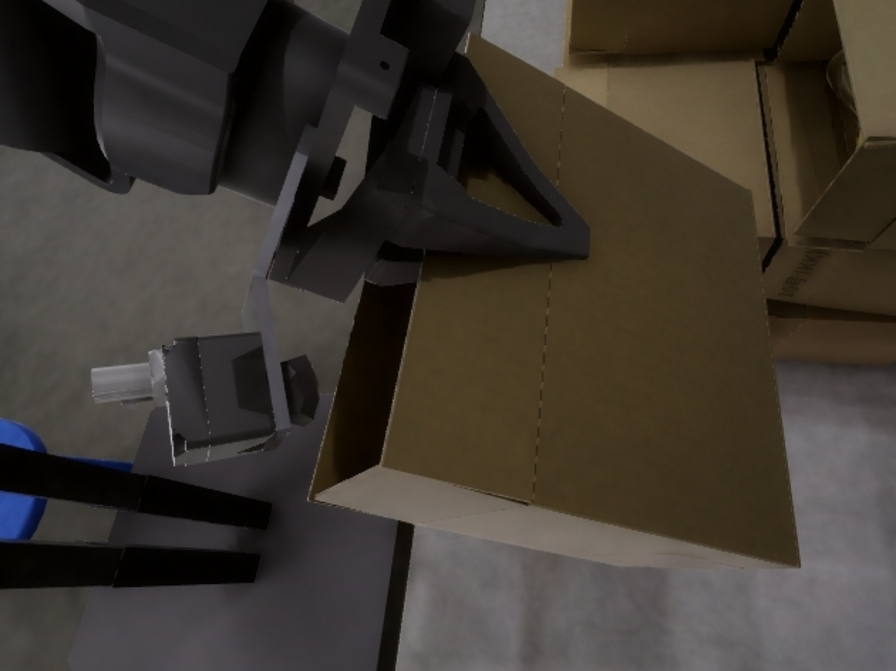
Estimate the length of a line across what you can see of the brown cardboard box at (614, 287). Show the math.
Physical size ~ 18.6 cm
Edges: (549, 551), (653, 135)
Size in pixels = sqrt((653 - 549)**2 + (551 - 135)**2) = 429 px
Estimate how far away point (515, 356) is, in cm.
16.9
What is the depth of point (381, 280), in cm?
18.0
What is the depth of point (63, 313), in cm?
167.5
